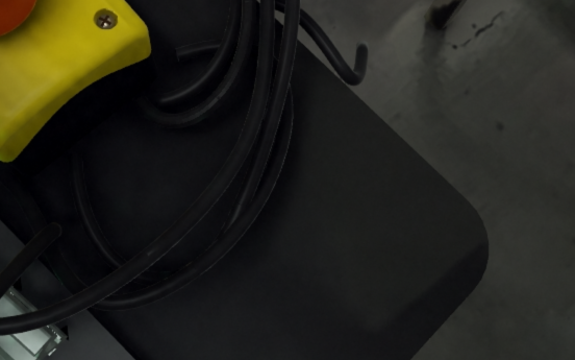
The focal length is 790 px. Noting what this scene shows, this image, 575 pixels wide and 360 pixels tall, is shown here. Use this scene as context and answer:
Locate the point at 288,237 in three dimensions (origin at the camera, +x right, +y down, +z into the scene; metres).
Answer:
(0.000, 0.023, 0.315)

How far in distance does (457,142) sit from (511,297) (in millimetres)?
240

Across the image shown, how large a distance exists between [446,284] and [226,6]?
0.147 metres

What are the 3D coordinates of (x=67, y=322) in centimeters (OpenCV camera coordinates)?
(-8.1, 5.3, 28.8)

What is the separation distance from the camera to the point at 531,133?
1191 millimetres

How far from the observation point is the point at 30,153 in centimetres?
29.1

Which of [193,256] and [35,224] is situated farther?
[193,256]

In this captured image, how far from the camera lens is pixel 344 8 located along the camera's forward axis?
3.986 ft

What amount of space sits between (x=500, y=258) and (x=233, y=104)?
2.941ft

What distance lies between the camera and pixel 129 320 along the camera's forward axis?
0.304 m

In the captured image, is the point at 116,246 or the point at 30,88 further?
the point at 116,246

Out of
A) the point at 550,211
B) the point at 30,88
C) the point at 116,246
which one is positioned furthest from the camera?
the point at 550,211

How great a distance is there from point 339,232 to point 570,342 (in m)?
0.919

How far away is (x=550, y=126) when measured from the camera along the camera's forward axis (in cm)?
119.5

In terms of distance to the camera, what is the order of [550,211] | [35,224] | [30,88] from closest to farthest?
[30,88] → [35,224] → [550,211]

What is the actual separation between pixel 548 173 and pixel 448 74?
21.0 cm

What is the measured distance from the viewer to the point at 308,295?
0.311 metres

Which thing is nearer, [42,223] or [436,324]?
[42,223]

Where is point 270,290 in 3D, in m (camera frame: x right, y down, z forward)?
(-0.007, 0.044, 0.310)

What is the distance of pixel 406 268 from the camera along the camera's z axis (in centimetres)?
31.6

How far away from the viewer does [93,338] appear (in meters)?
0.287

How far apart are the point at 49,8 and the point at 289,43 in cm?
8.7

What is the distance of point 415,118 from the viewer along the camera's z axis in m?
1.184
